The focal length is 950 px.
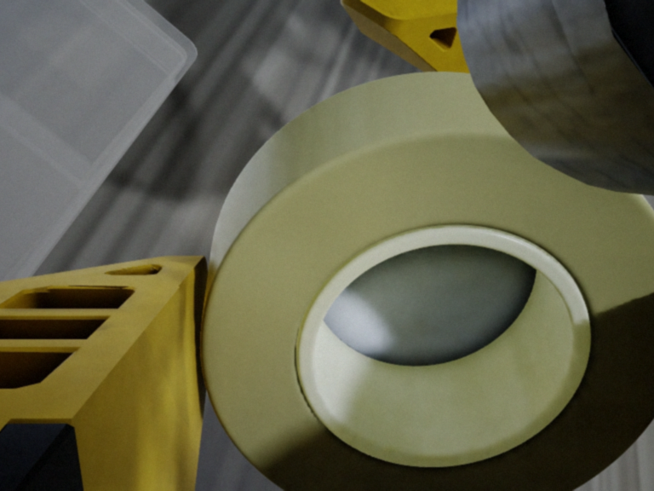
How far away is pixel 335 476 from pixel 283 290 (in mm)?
27

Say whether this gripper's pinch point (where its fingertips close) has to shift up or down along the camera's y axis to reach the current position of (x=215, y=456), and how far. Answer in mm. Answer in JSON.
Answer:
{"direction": "down", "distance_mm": 50}

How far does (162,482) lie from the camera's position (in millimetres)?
87

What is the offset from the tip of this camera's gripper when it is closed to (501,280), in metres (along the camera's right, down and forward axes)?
(0.010, -0.002, 0.005)

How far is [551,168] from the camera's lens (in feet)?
0.32

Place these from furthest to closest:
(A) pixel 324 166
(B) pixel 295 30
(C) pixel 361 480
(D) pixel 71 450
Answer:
(B) pixel 295 30 > (C) pixel 361 480 > (A) pixel 324 166 > (D) pixel 71 450

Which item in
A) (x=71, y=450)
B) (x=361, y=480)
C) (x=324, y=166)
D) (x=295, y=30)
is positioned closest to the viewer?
(x=71, y=450)

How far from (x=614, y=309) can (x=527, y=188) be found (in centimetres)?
1.9

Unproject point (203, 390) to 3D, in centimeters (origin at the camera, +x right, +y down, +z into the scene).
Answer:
(-1.5, 1.8, 11.5)

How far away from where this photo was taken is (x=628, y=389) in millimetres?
111

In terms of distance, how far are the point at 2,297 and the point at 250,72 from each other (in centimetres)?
30.2

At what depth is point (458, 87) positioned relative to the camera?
105mm

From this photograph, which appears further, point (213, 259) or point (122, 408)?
point (213, 259)

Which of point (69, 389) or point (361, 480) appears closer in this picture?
point (69, 389)

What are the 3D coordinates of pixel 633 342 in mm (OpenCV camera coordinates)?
(34, 11, 108)

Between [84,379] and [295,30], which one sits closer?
[84,379]

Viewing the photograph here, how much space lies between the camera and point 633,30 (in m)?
0.02

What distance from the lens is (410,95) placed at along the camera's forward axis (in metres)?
0.10

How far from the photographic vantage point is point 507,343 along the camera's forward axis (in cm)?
12.6

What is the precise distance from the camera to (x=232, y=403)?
110mm

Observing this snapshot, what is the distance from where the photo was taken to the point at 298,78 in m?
0.40

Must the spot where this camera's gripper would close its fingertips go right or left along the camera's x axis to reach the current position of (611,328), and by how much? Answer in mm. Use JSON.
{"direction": "right", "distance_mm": 19}

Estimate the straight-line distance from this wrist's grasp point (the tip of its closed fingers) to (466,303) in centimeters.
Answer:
0.9

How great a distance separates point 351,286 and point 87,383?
0.213 feet

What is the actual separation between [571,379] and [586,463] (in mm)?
13

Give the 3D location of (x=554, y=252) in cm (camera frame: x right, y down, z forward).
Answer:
(2.4, 0.1, 10.2)

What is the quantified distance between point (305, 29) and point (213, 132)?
11.2 centimetres
